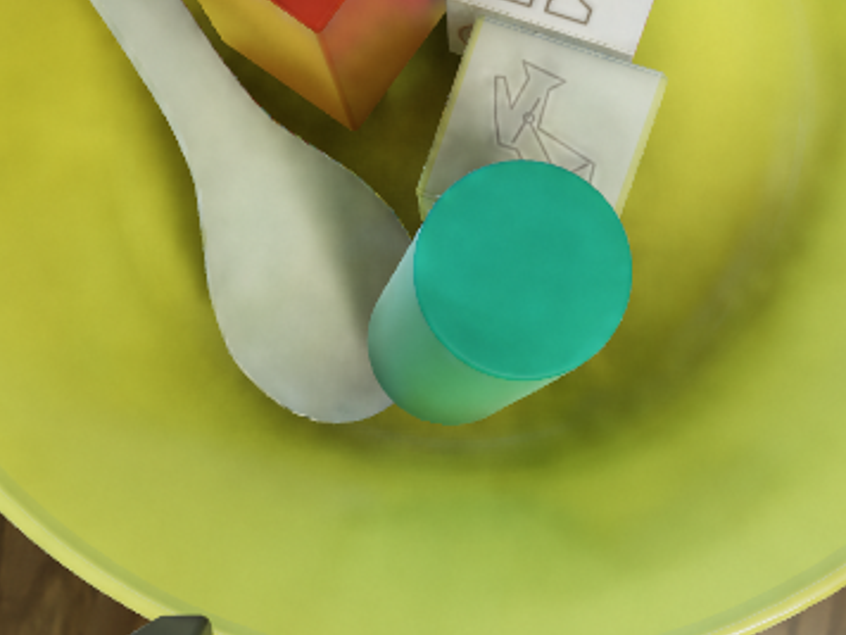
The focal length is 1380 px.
gripper opening for the green block at pixel <478, 303>: 2.7 cm
viewer distance to the white spoon at pixel <283, 208>: 22.5 cm
